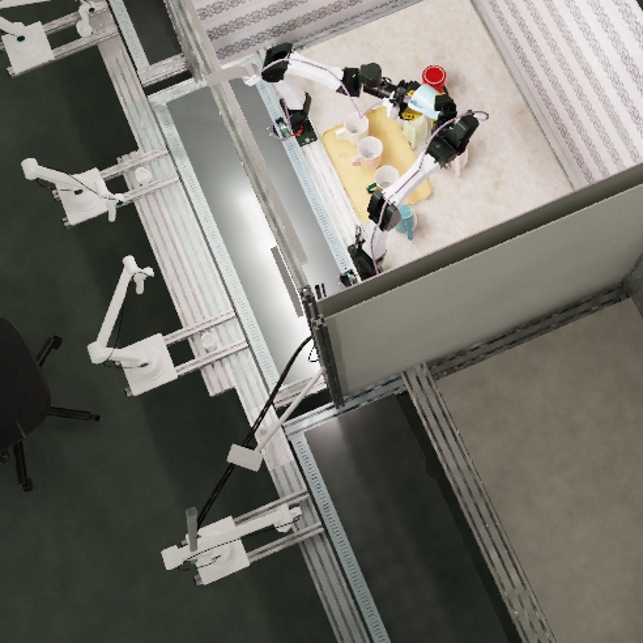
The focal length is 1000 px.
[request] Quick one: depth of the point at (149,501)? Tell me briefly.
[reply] Estimated at 13.0 feet.
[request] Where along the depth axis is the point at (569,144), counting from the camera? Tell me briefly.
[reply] 11.0 feet, roughly.
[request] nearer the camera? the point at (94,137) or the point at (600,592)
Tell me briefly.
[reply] The point at (600,592), by the look of it.
